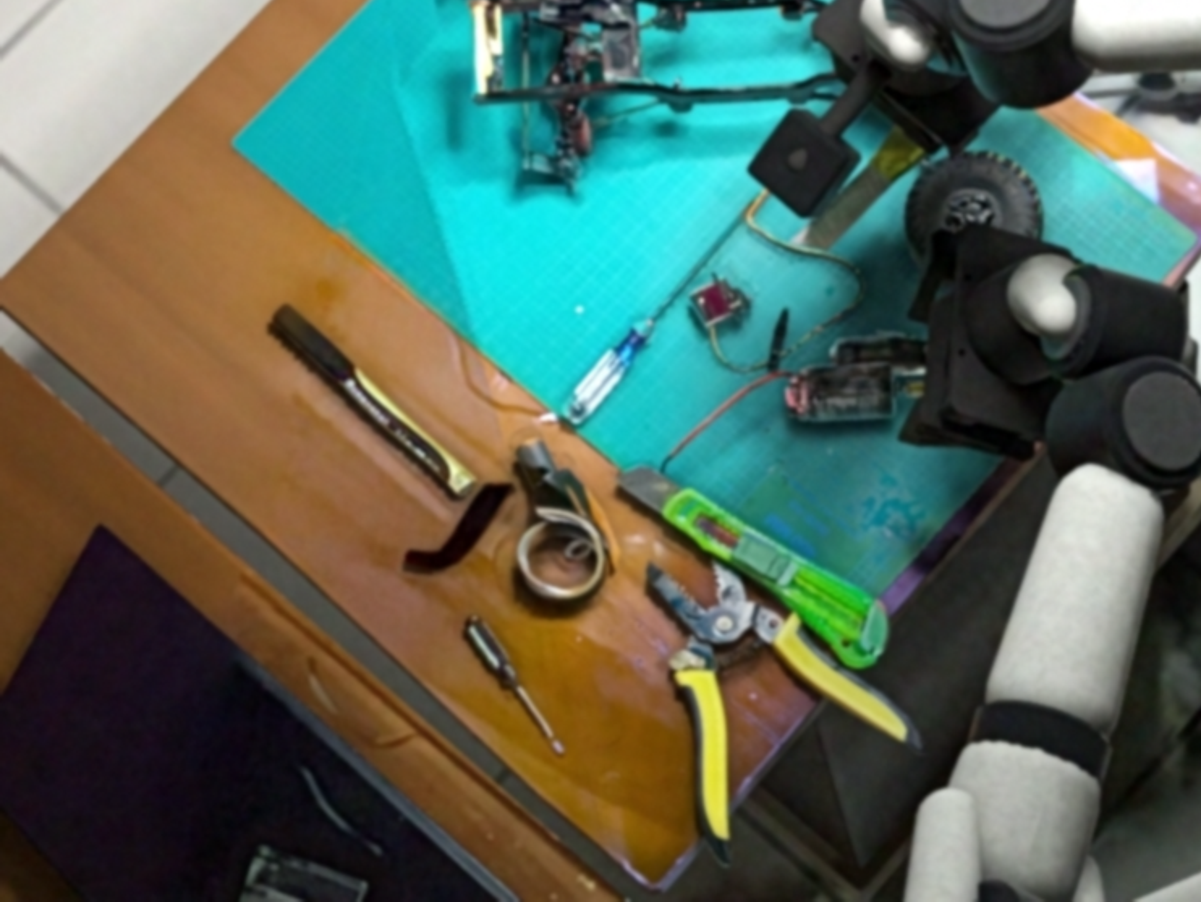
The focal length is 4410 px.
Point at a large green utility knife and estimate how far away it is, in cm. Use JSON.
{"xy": [814, 583], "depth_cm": 231.8}
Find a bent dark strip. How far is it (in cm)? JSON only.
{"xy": [489, 496], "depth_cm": 235.1}
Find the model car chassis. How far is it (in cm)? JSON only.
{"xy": [611, 10], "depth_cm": 239.7}
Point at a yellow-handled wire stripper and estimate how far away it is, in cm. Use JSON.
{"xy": [708, 716], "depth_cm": 229.3}
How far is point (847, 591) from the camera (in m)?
2.316
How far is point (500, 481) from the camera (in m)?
2.351
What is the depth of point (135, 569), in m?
2.342
